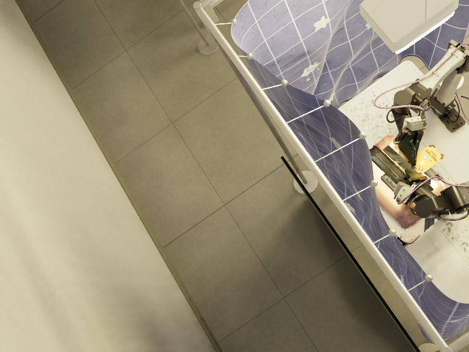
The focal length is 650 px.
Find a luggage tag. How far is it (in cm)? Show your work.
Position in the image: (426, 155)
Edge pixels: (414, 168), (437, 151)
Size in pixels = sqrt((437 - 414)^2 + (168 - 151)^2) = 29 px
Actual size: about 10.1 cm
Distance from the camera = focal length * actual size / size in pixels = 650 * 10.1 / 29 = 226.4 cm
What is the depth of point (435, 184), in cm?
215.4
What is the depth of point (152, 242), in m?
3.489
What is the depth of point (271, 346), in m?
3.276
